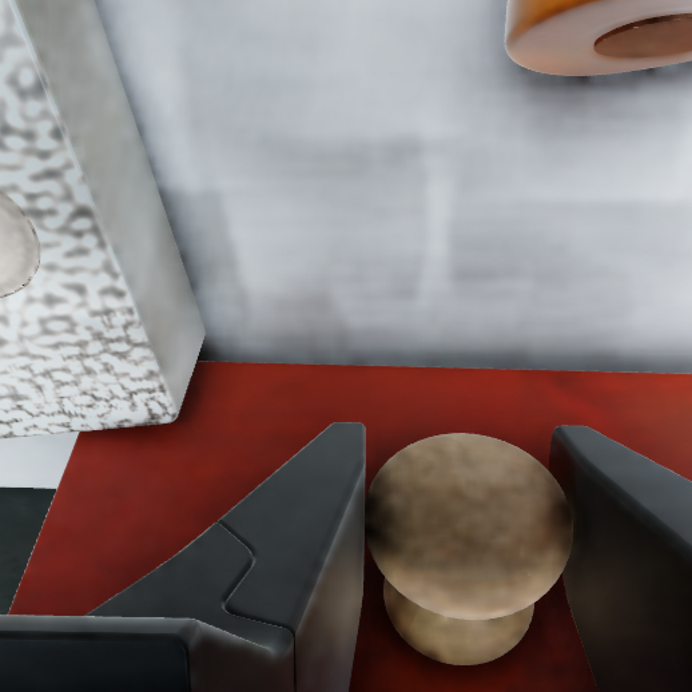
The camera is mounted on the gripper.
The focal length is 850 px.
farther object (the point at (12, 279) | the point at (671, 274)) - The point at (671, 274)
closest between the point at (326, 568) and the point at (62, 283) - The point at (326, 568)
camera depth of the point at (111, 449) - 12.8 cm
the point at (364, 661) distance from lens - 10.2 cm
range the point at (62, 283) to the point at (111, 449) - 2.9 cm
